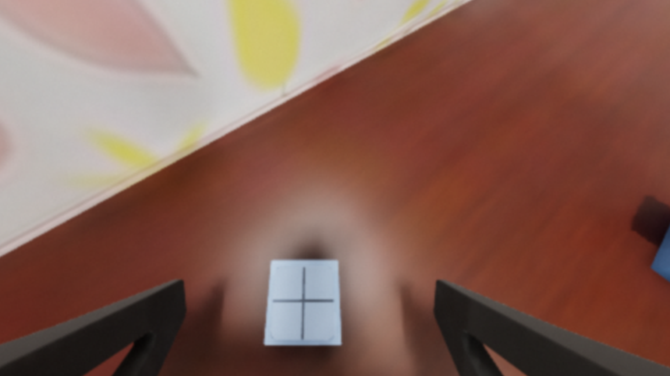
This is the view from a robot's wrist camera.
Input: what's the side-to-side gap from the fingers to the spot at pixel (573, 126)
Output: 19.7 centimeters right
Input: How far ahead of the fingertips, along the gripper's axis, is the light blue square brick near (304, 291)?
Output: 1.5 centimeters
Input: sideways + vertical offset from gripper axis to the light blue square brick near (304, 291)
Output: 0.3 centimeters left, 1.0 centimeters down
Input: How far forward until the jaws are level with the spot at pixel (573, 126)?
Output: 9.7 centimeters
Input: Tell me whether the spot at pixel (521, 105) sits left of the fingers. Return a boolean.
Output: false
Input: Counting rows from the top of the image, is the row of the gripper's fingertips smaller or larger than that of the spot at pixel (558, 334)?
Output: smaller
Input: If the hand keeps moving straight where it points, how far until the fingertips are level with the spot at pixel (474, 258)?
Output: 4.3 centimeters
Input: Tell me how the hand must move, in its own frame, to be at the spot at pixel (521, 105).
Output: 16.7 centimeters right, 7.8 centimeters up, 10.8 centimeters forward
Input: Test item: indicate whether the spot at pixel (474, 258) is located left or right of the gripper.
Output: right
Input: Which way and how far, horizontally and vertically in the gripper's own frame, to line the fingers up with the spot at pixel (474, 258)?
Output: 9.1 centimeters right, 1.3 centimeters down
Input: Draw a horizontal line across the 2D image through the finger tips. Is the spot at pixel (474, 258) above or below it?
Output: above
